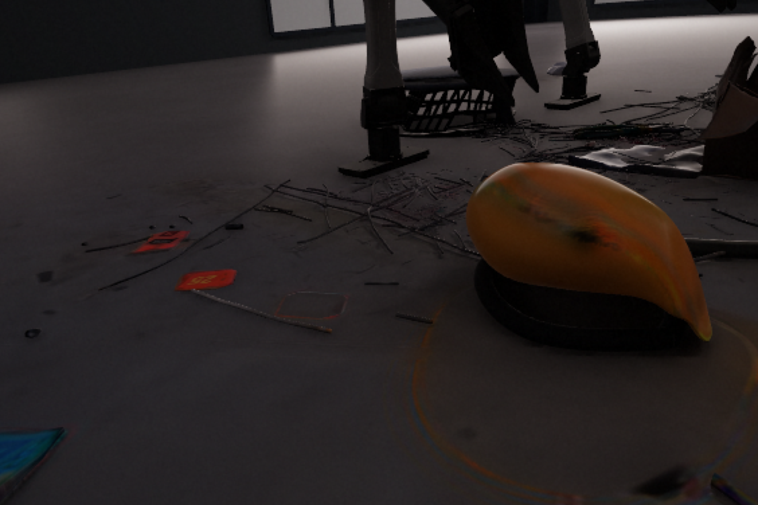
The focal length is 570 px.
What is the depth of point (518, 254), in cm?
47.5
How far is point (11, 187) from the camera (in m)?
1.247
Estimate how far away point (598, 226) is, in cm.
45.1
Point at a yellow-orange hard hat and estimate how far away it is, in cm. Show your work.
Pixel: (547, 249)
Opposite edges: (482, 257), (693, 257)
Span in pixels = 693 - 482 = 211 px
Physical span: about 17.2 cm
Distance = focal length * physical span / span in pixels = 570 * 17.2 / 211 = 46.5 cm
